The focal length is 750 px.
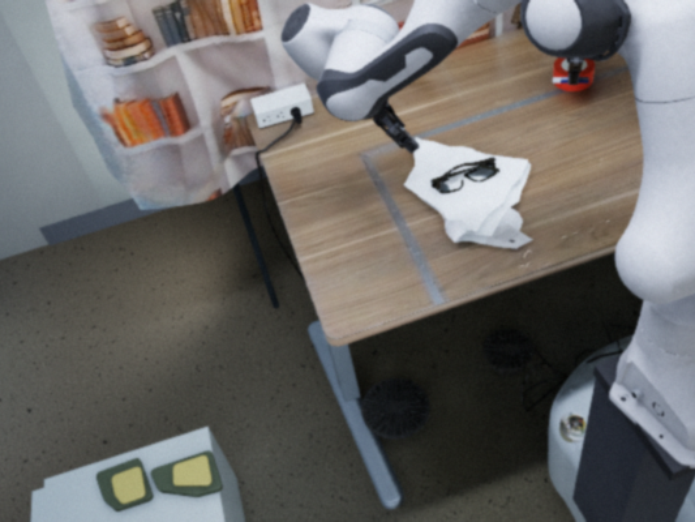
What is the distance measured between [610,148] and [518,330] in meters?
0.821

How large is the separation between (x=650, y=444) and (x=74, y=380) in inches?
74.20

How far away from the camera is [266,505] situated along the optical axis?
207.0 cm

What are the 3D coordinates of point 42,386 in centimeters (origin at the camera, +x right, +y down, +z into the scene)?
(-99.0, 40.8, 244.8)

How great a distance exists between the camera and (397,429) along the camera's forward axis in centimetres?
210.0

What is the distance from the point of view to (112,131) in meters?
1.698

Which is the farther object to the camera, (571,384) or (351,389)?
(351,389)

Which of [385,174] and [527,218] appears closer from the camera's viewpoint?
[527,218]

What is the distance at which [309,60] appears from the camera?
1.183 m

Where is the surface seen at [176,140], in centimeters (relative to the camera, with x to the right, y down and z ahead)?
(-39.2, -27.7, 173.1)

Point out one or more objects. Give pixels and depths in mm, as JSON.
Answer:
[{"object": "white cloth", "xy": [477, 217], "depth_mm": 1469}, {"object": "dark round disc", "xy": [398, 398], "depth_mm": 2165}, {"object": "black glasses", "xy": [484, 168], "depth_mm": 1564}, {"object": "white power strip", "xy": [271, 112], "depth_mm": 1756}]

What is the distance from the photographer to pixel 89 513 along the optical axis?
70.96 inches

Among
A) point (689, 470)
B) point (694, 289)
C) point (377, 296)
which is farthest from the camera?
point (377, 296)

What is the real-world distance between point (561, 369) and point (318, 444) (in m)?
0.743

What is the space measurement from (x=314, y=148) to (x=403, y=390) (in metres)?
0.821

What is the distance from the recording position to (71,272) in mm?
2780

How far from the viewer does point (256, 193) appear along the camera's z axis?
2.922m

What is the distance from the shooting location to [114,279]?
272.2 cm
